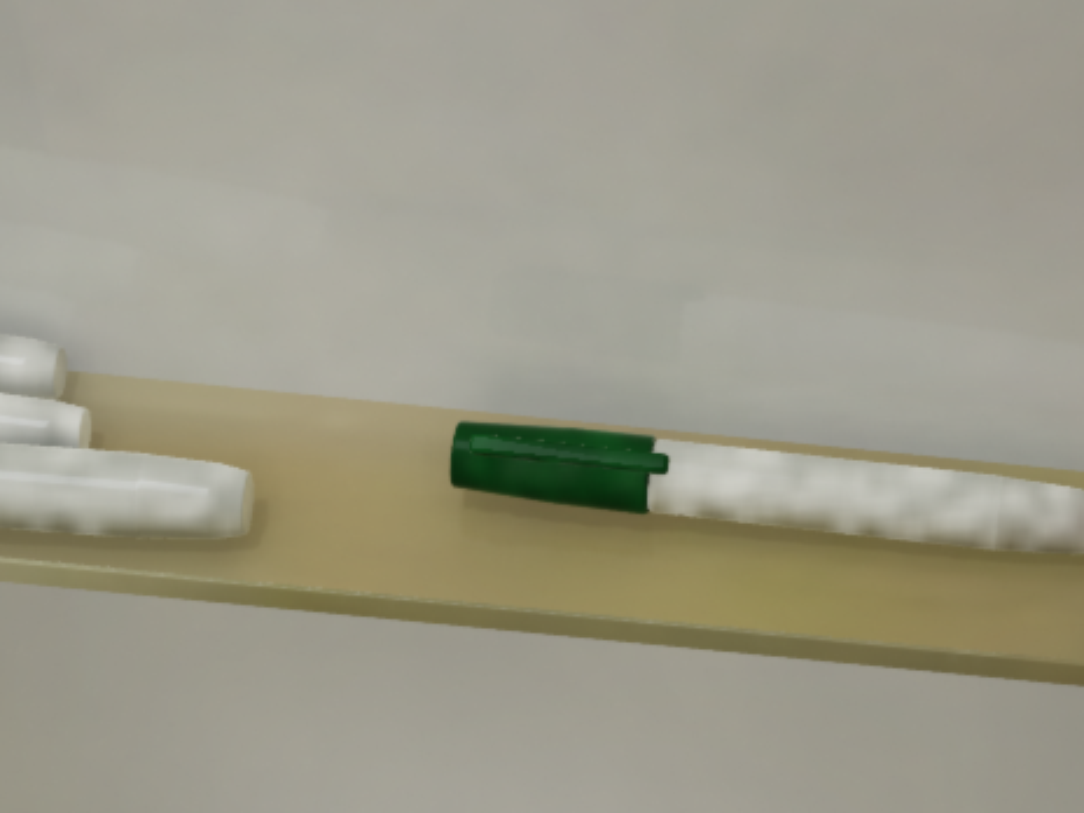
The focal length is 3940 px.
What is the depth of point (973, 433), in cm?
84.8
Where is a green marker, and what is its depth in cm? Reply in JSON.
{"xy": [718, 470], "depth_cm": 83.6}
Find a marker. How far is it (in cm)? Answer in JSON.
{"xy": [68, 482], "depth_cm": 84.6}
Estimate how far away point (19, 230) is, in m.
0.860
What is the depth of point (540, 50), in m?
0.789
